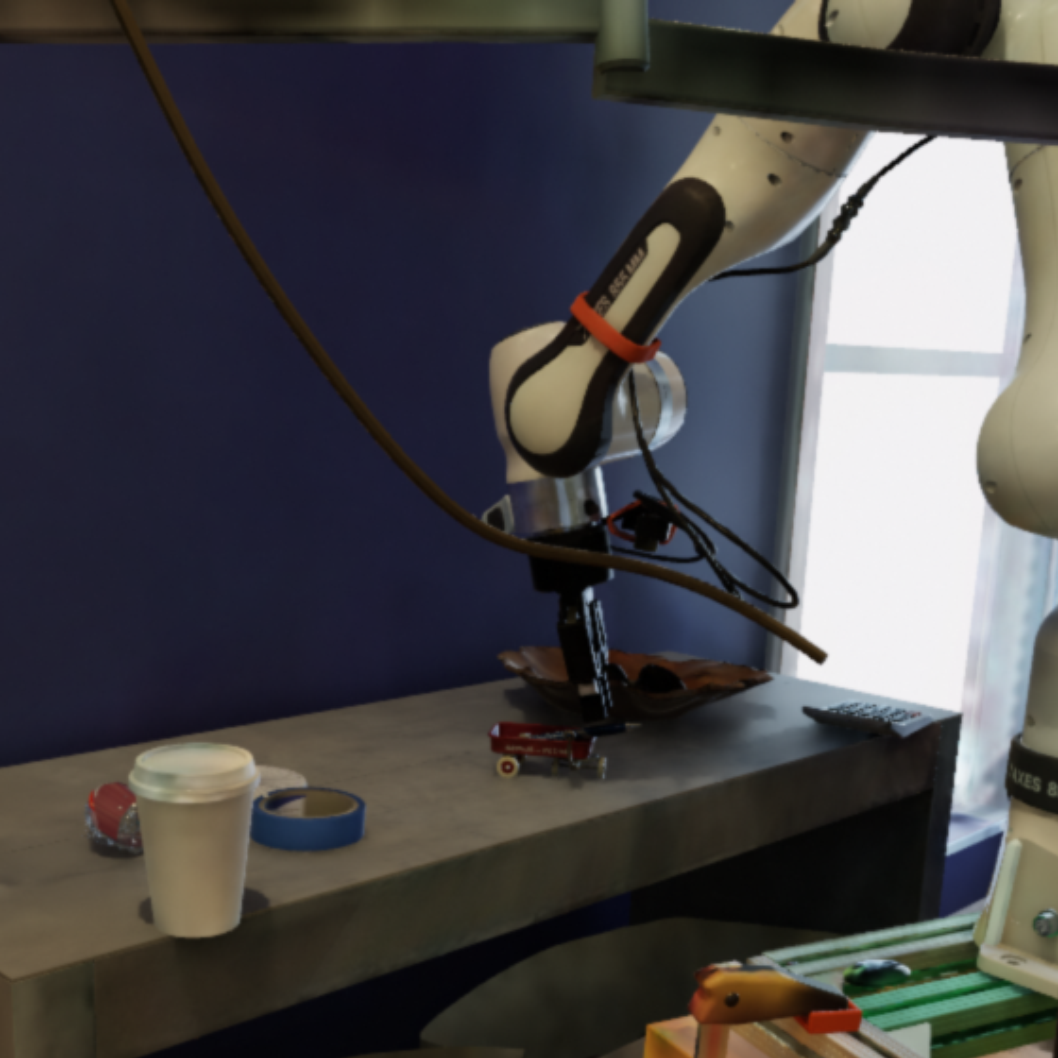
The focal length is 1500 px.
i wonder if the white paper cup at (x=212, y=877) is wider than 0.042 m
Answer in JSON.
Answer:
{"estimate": true}
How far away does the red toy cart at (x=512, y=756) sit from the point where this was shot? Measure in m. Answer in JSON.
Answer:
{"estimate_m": 1.43}
